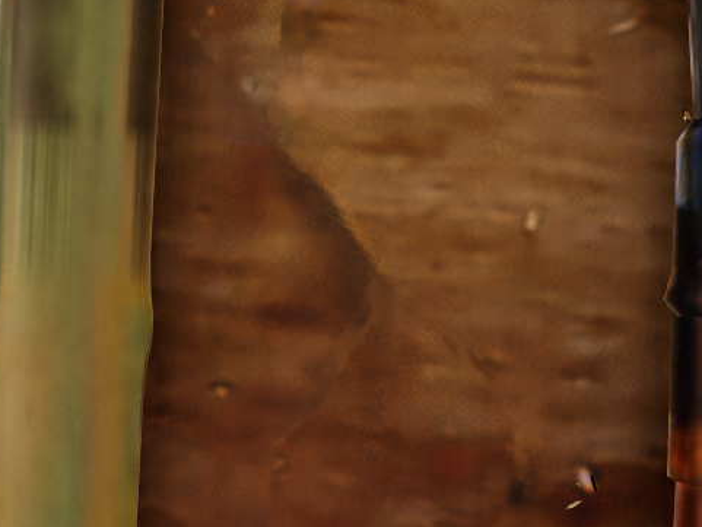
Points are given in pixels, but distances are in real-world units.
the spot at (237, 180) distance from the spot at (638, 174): 7cm
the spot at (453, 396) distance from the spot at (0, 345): 7cm
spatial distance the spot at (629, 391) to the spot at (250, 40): 9cm
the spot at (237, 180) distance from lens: 20cm
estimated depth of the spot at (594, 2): 19cm
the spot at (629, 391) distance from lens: 19cm
